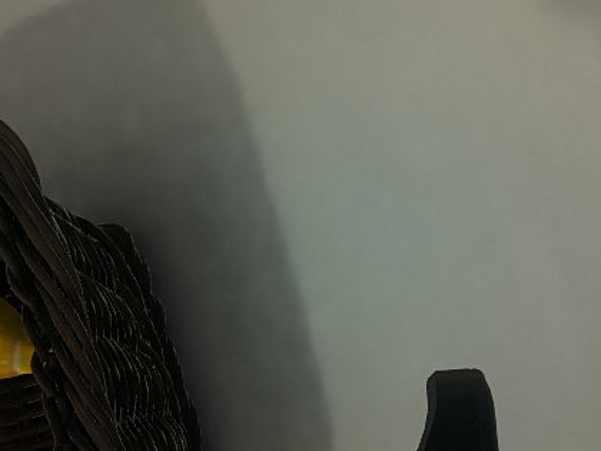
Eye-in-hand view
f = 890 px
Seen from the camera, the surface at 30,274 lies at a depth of 227 mm.
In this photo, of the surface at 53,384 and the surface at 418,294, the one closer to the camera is the surface at 53,384.
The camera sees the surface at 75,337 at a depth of 222 mm.
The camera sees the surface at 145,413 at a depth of 272 mm.
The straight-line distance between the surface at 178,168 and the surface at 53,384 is 122 mm.
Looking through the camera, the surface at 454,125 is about 289 mm away.
